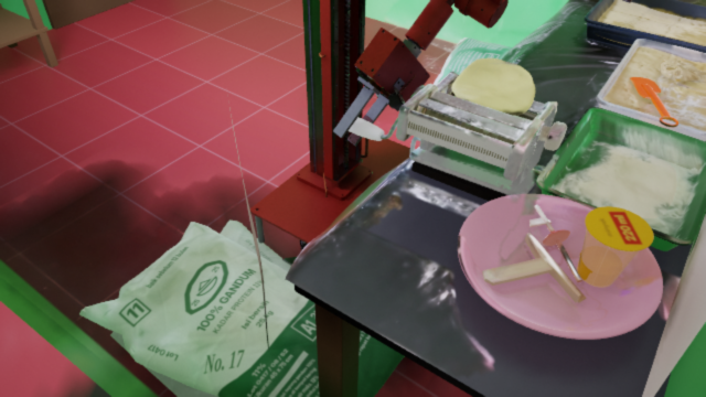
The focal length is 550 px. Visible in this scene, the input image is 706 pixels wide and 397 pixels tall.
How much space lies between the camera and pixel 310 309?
4.716 feet

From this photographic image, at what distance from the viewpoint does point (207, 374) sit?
4.217ft

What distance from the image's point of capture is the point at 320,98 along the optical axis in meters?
1.546

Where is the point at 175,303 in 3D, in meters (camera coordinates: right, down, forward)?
(-0.466, 0.277, 1.434)

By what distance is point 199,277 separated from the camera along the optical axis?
1502 mm

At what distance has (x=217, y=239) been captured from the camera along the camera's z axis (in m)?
1.627

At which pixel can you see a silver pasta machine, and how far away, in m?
(495, 168), 0.826 m

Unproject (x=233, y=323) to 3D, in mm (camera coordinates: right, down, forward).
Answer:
(-300, 313, 1365)

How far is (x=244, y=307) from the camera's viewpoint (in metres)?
1.394

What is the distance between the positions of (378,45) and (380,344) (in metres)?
0.807

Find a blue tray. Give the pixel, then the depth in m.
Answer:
(620, 31), 1.157 m

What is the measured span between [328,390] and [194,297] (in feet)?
2.412

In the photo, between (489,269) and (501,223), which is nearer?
(489,269)

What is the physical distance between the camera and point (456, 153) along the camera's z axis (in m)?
0.855

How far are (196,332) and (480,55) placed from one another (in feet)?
6.027

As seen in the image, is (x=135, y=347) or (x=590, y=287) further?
(x=135, y=347)

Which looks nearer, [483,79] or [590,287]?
[590,287]

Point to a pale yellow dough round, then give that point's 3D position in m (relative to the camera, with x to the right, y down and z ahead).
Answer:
(498, 75), at (0.215, -0.182, 0.808)

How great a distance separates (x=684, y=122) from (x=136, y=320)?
129.1cm

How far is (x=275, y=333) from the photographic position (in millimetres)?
1341
